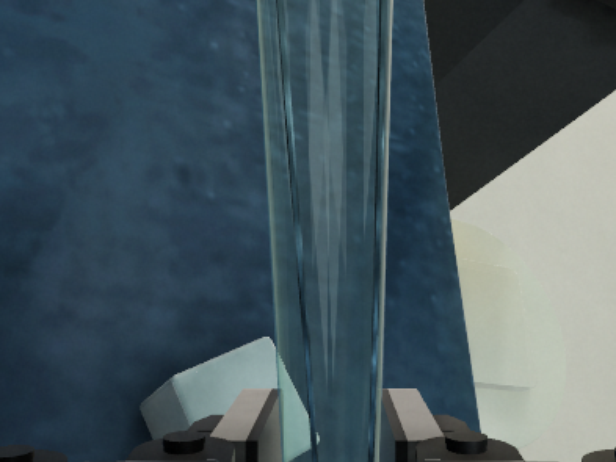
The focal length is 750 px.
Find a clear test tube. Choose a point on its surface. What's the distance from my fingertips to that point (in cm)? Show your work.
Where the fingertips would meet: pixel (329, 458), depth ≈ 12.6 cm
Clear test tube: pixel (323, 7), depth ≈ 8.6 cm
Ahead = object depth - fingertip depth = 8.6 - 12.6 = -4.0 cm
Right of the fingertips ≈ 0.0 cm
Down from the fingertips ≈ -6.5 cm
Total distance = sqrt(ahead^2 + right^2 + down^2) = sqrt((-4.0)^2 + 0.0^2 + (-6.5)^2) = 7.6 cm
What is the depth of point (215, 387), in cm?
22.3
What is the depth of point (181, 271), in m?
0.273
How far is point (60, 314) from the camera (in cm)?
24.5
